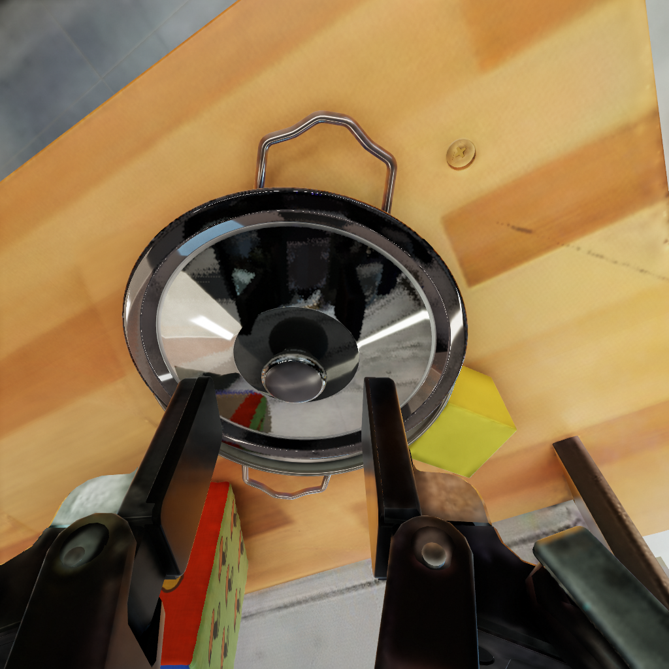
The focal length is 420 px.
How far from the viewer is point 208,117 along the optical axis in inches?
4.77

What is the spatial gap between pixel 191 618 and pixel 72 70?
73.7cm

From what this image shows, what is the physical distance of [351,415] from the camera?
140mm

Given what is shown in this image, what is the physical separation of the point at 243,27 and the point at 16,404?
0.176 metres

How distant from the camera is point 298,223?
100mm

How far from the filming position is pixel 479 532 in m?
0.069

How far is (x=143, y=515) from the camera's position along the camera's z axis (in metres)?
0.069

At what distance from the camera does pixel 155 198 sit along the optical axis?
0.134m

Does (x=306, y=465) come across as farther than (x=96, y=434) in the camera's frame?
No

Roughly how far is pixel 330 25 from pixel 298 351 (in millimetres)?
86

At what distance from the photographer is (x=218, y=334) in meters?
0.118

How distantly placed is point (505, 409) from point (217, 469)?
136mm

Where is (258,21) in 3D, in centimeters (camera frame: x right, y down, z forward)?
(-2.0, -8.1, 10.9)

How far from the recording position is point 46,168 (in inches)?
5.08

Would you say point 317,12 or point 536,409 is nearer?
point 317,12

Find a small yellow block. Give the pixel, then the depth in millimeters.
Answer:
(460,428), 145 millimeters

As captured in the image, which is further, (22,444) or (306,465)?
(22,444)

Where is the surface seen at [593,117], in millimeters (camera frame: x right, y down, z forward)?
(74, -62, 120)
